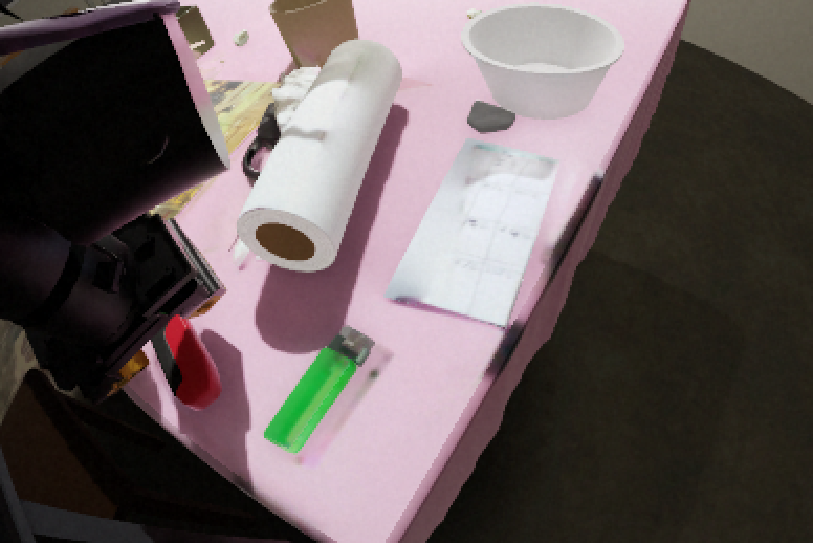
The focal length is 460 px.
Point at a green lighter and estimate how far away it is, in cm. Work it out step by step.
Location: (359, 346)
Endpoints: (277, 446), (360, 332)
Apparent span = sqrt((360 - 277)**2 + (446 - 332)**2) = 141 px
Actual span ~ 8.1 cm
Distance = focal length * actual span / apparent span = 460 * 8.1 / 141 = 26.4 cm
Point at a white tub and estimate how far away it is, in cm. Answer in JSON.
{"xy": [560, 40], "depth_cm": 34.9}
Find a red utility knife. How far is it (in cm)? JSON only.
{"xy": [202, 388], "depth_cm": 25.0}
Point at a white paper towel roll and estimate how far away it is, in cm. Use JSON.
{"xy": [304, 183], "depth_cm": 24.7}
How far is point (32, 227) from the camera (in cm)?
10.5
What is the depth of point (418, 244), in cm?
29.4
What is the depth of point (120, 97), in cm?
9.0
